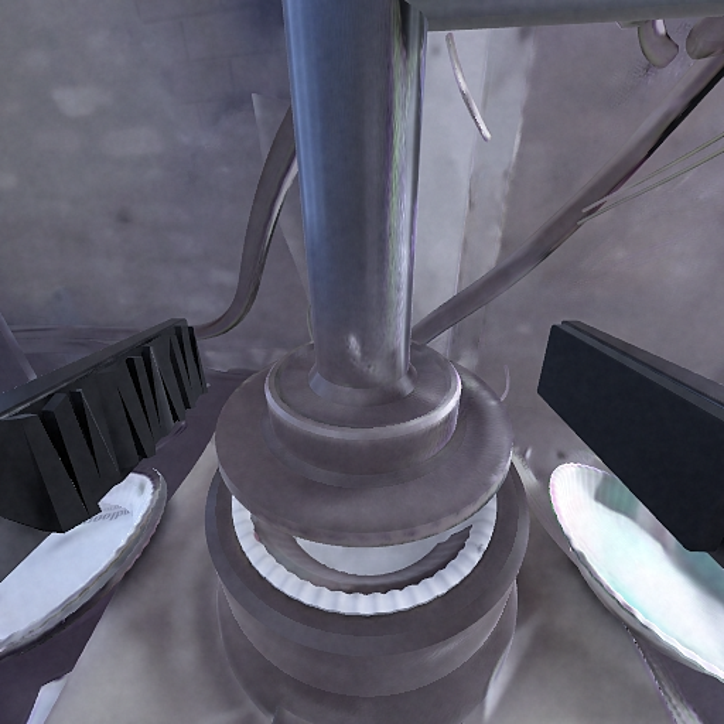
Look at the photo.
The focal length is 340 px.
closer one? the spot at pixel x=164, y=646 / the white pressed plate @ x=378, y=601 white pressed plate @ x=378, y=601
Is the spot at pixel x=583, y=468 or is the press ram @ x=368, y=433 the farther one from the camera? spot at pixel x=583, y=468
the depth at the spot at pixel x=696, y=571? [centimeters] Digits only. 27.7
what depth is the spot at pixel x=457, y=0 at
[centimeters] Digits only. 10.0
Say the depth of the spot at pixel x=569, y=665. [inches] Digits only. 7.9
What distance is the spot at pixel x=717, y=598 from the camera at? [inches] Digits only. 10.1
